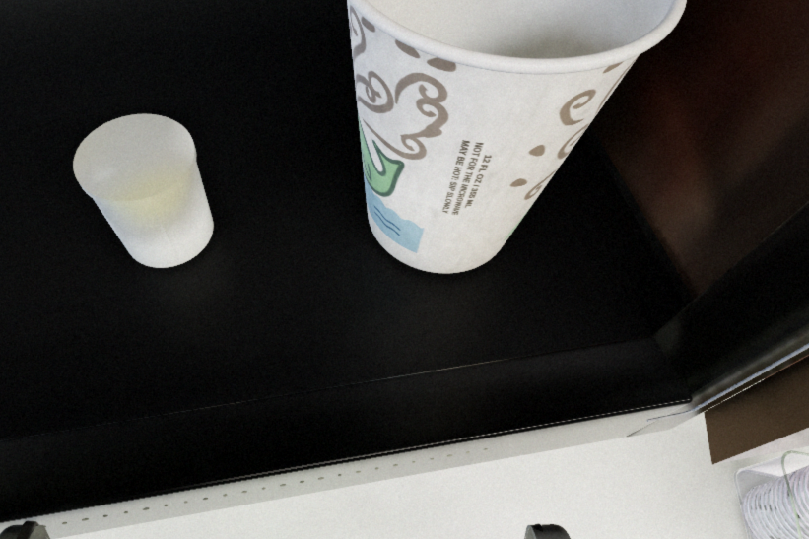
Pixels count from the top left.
**In which direction and by how much should the end effector translate sideways to align with the white paper cup at (503, 54)? Reply in plain English.**
It comes to 72 mm right.

**Which side would I find the spot at (565, 338) on relative to my fingers, left or right? Reply in plain English.**
Confirmed: right.

**What lateral offset separates the spot at (356, 156) from the gripper's fingertips? Reply in plain English.**
21 mm right or so.

**The white paper cup at (503, 54) — how far ahead of the fingertips along the approach axis? Reply in plain English.**
Around 140 mm to go.

**The spot at (356, 156) — how far ahead of the fingertips along the approach axis? Reply in plain English.**
Still 166 mm.

